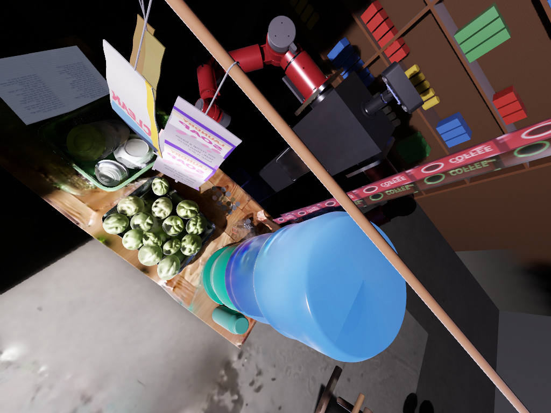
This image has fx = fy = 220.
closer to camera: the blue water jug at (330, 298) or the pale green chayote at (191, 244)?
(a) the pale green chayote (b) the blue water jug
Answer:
b
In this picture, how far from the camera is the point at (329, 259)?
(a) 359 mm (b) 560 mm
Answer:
a
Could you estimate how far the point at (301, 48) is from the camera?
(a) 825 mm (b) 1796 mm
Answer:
a
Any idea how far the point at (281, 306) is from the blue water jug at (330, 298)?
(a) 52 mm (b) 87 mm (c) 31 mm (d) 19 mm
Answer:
b
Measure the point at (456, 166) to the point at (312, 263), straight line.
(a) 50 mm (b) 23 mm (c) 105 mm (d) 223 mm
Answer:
d
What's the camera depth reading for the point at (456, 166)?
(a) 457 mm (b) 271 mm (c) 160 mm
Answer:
b
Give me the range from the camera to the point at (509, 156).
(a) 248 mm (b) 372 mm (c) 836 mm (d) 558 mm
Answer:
a
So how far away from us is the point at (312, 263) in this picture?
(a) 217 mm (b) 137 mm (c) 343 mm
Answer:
c
